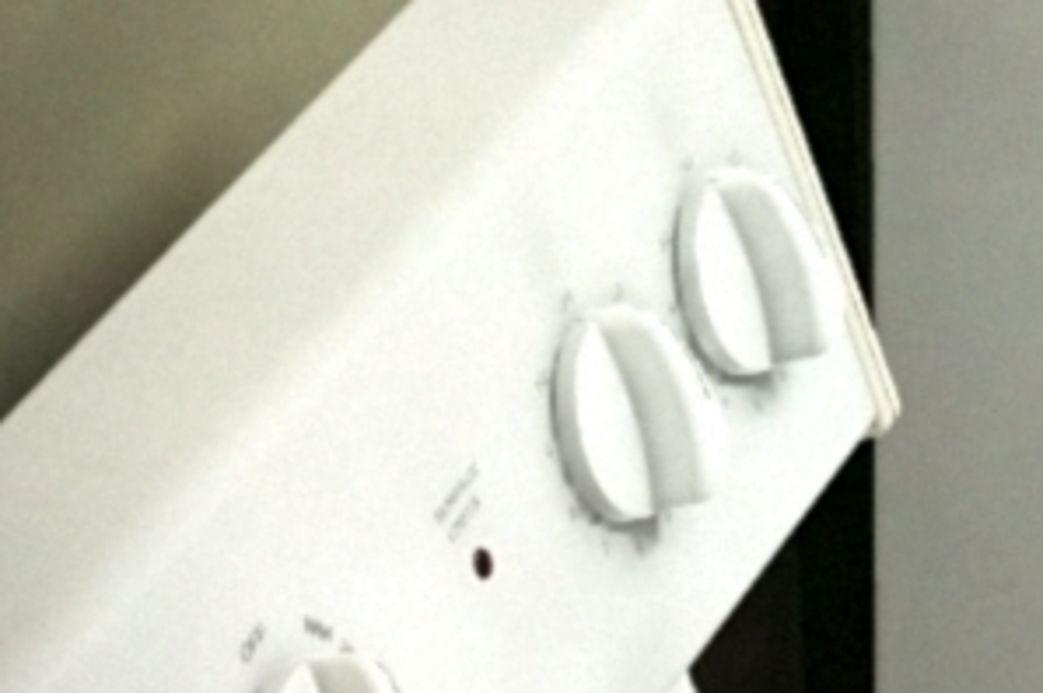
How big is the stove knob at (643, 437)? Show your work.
True size ≈ 4.9 cm
Edge pixels: (614, 308), (660, 510)
Apparent size = √((660 − 614)² + (510 − 308)²) = 207 px
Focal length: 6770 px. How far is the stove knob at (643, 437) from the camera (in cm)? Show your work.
Distance = focal length × true size / apparent size = 6770 × 4.9 / 207 = 160.3 cm
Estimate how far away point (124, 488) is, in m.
1.413
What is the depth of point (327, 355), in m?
1.466
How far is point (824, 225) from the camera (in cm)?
167.1
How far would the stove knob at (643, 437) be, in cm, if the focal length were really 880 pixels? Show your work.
Distance = focal length × true size / apparent size = 880 × 4.9 / 207 = 20.8 cm
